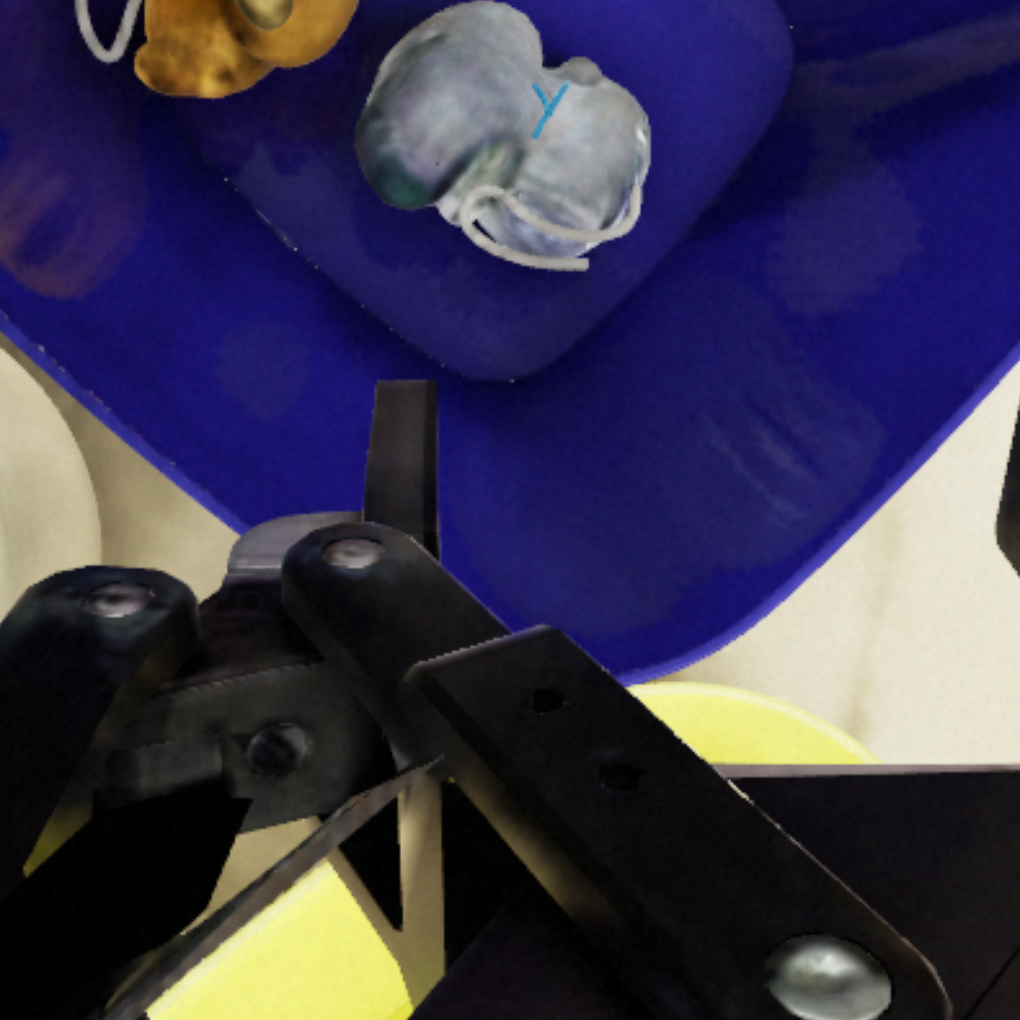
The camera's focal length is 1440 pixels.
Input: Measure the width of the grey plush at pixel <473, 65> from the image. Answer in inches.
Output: Around 2.0 in across.
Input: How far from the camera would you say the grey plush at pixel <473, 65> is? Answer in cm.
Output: Close to 24.8 cm.
